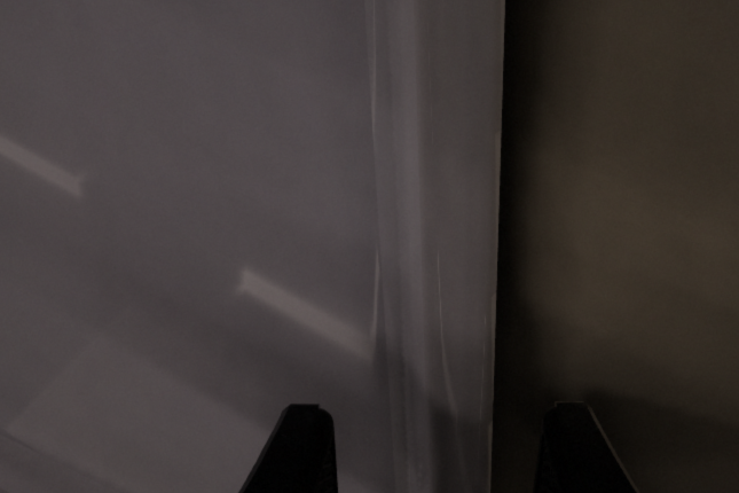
Tell me whether the spot at pixel (282, 76) is above or below the gripper axis in the wrist view, and how far. Roughly is fine. Answer in a sentence.
In the tool frame, the up-or-down offset from the tool line to the spot at pixel (282, 76) is 5 cm up.
I want to know the distance between the gripper fingertips and the spot at pixel (0, 17). Roughly is fine. Reply in plain English.
Distance from the fingertips to the spot at pixel (0, 17): 10 cm.
In the direction the gripper is pointing, how far off is the spot at pixel (282, 76)? Roughly is fine. Answer in a sentence.
The along-axis distance from the fingertips to the spot at pixel (282, 76) works out to 2 cm.
Is the spot at pixel (282, 76) leftward or rightward of the gripper? Answer in a sentence.
Relative to the gripper, the spot at pixel (282, 76) is on the left.
